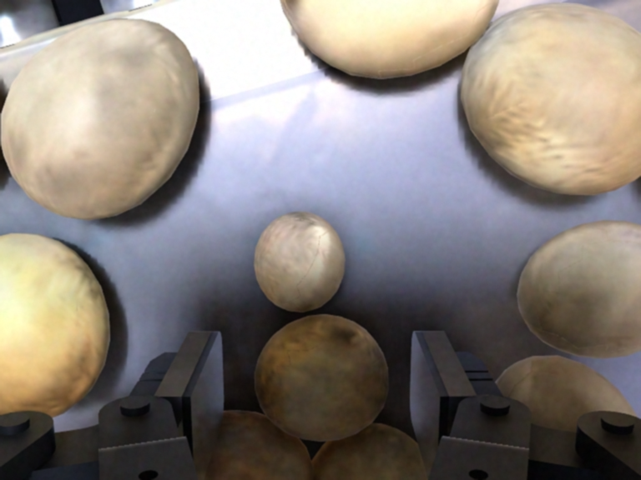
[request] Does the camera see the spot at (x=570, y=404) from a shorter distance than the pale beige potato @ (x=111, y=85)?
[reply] no
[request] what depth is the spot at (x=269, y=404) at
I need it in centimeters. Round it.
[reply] about 16 centimeters
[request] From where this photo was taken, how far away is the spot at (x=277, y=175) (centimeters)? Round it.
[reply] about 17 centimeters
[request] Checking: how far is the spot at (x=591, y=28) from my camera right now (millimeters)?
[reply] about 134 millimeters
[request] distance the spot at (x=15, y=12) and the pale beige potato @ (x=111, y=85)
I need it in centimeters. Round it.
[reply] about 4 centimeters
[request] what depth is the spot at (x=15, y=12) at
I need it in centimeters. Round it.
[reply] about 16 centimeters
